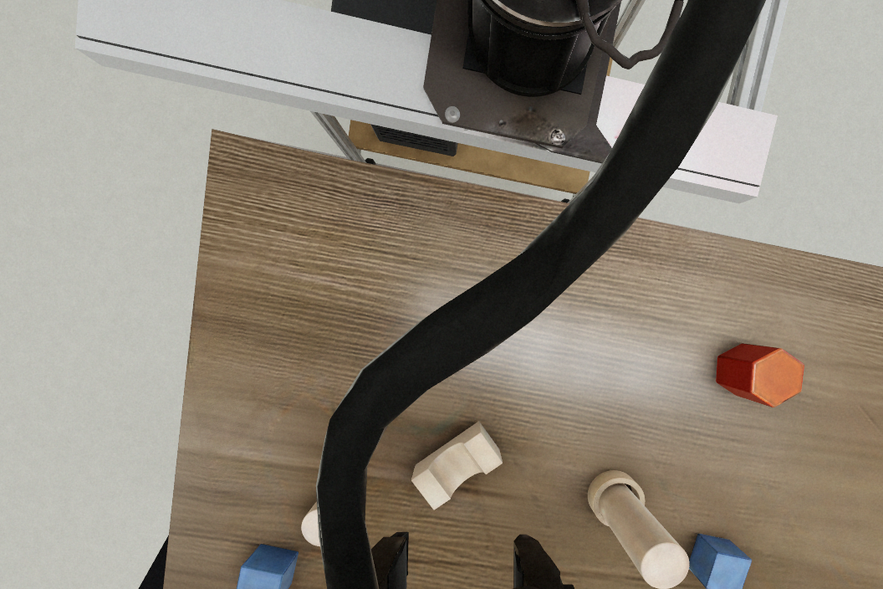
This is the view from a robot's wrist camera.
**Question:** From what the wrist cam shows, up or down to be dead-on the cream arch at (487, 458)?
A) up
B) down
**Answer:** A

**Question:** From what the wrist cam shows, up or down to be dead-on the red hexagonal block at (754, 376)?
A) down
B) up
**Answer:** B

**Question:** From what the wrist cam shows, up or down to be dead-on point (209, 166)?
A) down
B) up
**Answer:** B

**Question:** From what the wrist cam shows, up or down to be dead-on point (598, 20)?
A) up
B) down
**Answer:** A

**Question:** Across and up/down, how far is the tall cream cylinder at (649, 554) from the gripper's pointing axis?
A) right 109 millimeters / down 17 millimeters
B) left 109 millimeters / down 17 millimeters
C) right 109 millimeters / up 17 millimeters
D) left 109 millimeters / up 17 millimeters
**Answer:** A

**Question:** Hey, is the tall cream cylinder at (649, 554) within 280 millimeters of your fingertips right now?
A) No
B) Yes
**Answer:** B

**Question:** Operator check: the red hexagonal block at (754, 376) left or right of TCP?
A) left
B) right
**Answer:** B

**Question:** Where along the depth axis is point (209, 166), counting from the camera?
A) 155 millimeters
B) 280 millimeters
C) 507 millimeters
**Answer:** B

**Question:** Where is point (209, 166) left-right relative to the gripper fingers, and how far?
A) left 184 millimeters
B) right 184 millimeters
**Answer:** A

